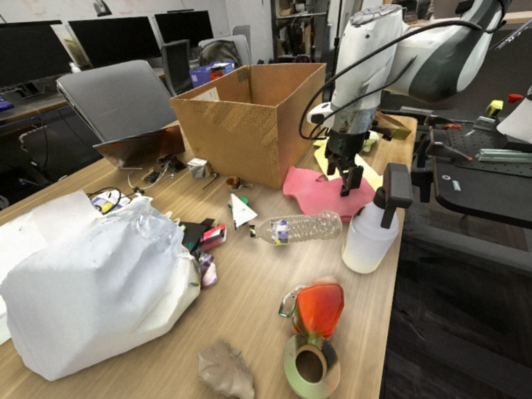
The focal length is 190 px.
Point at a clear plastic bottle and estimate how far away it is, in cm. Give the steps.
Location: (298, 223)
Edge pixels: (255, 233), (341, 223)
Size in pixels = √((341 − 255)² + (233 − 223)²) = 87 px
True size ≈ 20.0 cm
Distance from the camera = focal length × true size ÷ size in pixels = 190 × 20.0 ÷ 87 = 43.7 cm
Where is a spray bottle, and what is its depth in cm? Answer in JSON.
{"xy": [382, 231], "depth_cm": 31.9}
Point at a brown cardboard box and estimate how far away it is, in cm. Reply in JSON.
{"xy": [254, 132], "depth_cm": 52.7}
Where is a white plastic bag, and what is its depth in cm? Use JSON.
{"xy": [98, 290], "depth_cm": 23.4}
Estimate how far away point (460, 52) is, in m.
0.269
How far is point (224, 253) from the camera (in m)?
0.485
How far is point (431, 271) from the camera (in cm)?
107.5
